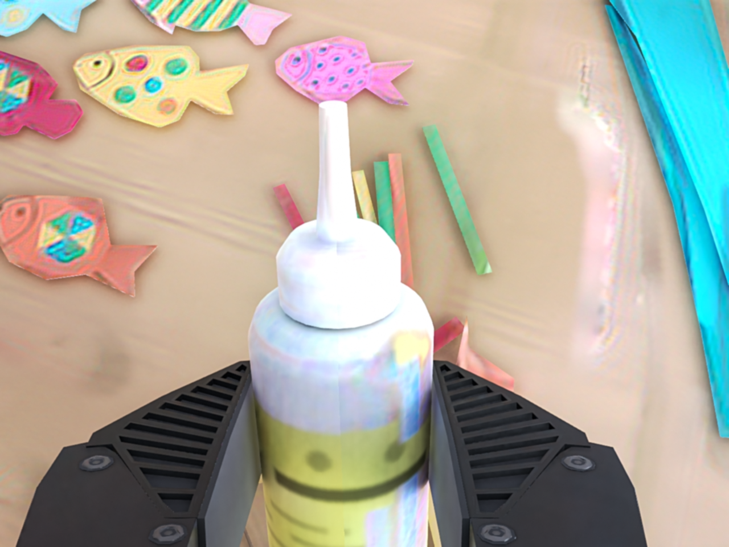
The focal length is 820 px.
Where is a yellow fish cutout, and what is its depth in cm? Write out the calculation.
Pixel: (136, 74)
Edge pixels: (78, 84), (231, 87)
Size in pixels = sqrt((231 - 78)**2 + (87 - 84)**2) = 153 px
Real size ~ 6.2 cm
Distance = focal length * real size / size in pixels = 820 * 6.2 / 153 = 33.2 cm
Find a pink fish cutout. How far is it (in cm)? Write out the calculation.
Pixel: (340, 56)
Edge pixels: (275, 68), (403, 71)
Size in pixels = sqrt((403 - 275)**2 + (71 - 68)**2) = 128 px
Real size ~ 5.3 cm
Distance = focal length * real size / size in pixels = 820 * 5.3 / 128 = 34.0 cm
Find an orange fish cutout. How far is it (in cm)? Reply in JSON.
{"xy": [25, 240], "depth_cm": 29.7}
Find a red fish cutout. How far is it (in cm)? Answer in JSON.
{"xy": [16, 98], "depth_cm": 32.7}
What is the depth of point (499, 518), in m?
0.123
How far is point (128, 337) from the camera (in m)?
0.284
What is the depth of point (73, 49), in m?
0.344
